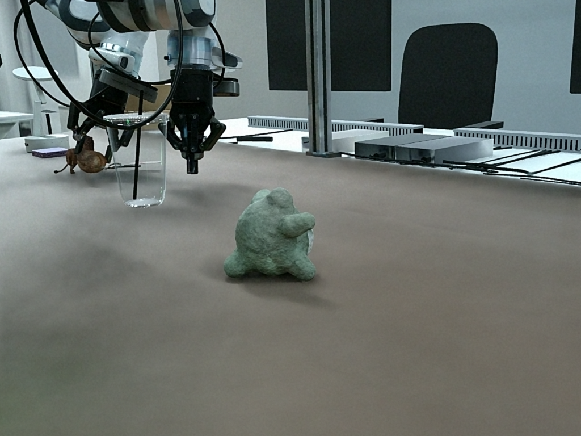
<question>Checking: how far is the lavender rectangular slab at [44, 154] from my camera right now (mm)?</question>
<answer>about 1607 millimetres</answer>
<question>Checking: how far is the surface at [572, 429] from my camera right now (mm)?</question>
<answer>about 367 millimetres</answer>
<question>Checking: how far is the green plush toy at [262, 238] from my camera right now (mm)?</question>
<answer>about 613 millimetres</answer>
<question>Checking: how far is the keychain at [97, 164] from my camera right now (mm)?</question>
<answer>about 1262 millimetres</answer>
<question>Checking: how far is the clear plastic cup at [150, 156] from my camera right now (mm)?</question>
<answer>about 965 millimetres</answer>
